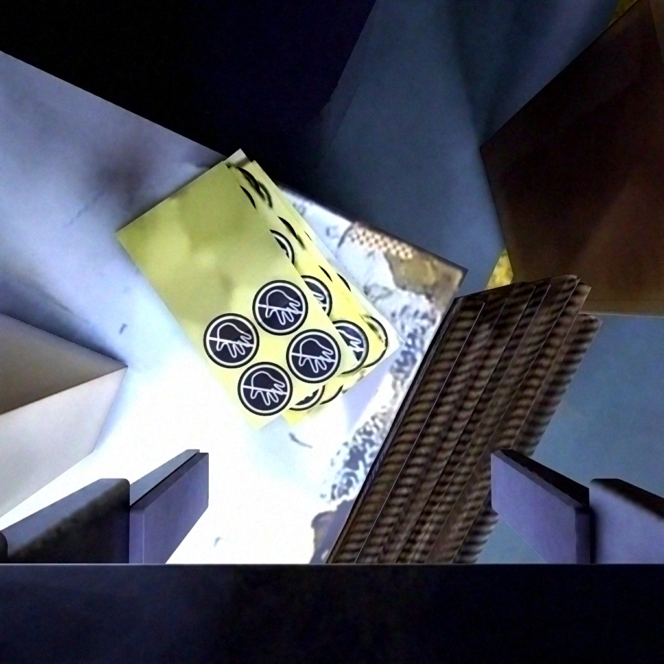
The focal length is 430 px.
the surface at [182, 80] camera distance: 61.3 cm
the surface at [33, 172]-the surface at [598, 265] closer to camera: The surface at [33, 172]
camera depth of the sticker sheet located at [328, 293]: 31.4 cm
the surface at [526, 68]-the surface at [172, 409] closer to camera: The surface at [172, 409]
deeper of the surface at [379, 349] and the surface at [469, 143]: The surface at [469, 143]
